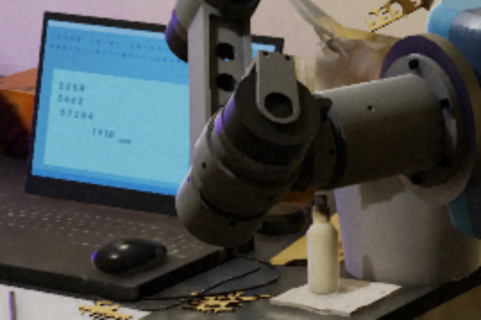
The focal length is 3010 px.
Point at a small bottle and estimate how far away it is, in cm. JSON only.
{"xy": [324, 245], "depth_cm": 342.1}
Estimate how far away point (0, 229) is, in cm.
366.3
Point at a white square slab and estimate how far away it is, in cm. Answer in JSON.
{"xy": [356, 301], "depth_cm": 340.8}
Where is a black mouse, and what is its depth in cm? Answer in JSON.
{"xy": [113, 263], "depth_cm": 345.7}
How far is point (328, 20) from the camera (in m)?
3.502
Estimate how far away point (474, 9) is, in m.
2.921
